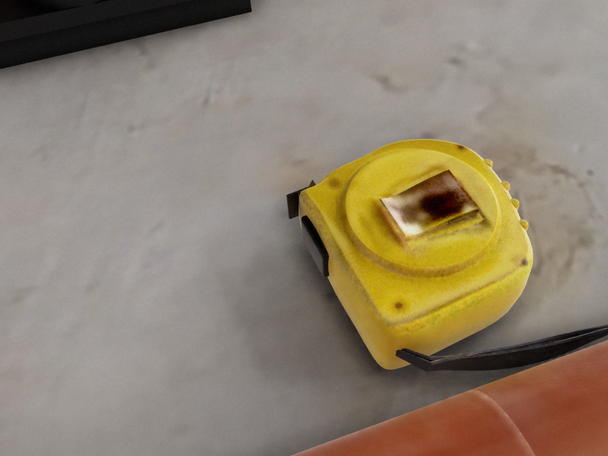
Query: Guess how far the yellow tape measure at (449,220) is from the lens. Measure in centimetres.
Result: 20.6 cm
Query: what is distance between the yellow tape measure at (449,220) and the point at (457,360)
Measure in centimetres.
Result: 4.8 cm
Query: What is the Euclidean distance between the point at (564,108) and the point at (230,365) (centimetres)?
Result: 20.8 cm
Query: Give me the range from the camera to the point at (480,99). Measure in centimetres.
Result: 30.3 cm
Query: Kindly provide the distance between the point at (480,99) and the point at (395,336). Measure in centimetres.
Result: 16.3 cm
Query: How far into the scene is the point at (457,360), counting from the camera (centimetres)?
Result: 19.6 cm
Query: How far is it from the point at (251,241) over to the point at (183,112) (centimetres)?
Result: 9.0 cm
